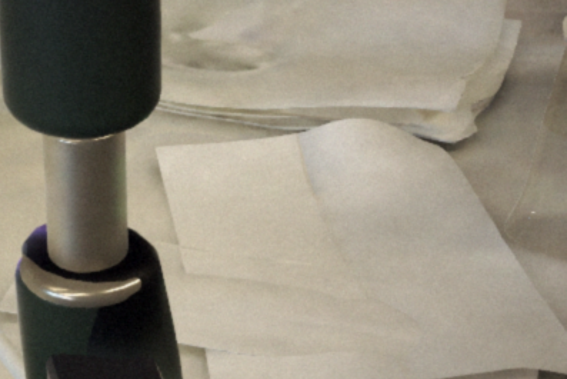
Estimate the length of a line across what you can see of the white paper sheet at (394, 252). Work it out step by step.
Real span ≈ 15.3 cm
Edge pixels: (191, 273), (505, 241)
Span in pixels = √((505 - 191)² + (273 - 241)²) = 316 px
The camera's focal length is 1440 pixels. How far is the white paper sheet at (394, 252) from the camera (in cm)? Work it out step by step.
Distance = focal length · real span / span in pixels = 1440 · 15.3 / 316 = 69.7 cm
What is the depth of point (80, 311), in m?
0.260
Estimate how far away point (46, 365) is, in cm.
26.8
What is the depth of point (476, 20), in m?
0.896
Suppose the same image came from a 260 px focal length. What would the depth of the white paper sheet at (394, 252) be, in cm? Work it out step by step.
Distance = focal length · real span / span in pixels = 260 · 15.3 / 316 = 12.6 cm
